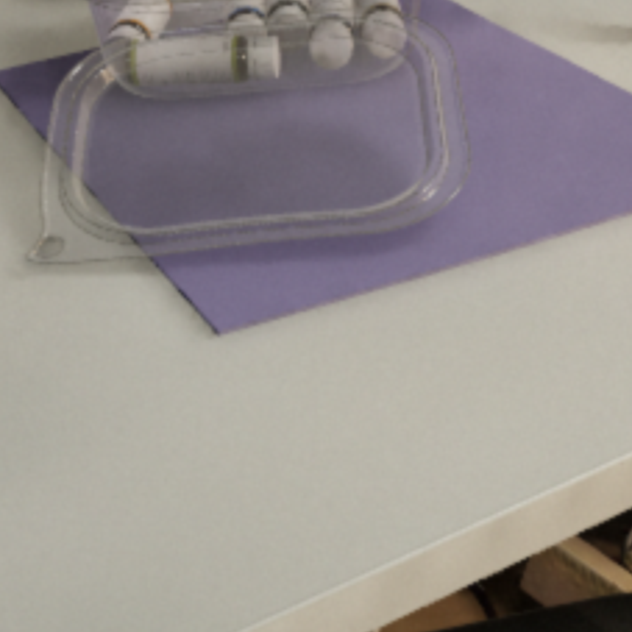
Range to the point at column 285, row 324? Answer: 0.595 m.
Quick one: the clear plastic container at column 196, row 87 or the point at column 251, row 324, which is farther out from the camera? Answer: The clear plastic container at column 196, row 87.
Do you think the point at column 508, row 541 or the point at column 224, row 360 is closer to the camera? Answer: The point at column 508, row 541.
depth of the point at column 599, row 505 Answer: 0.509 m.
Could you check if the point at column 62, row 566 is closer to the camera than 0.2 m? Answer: No.
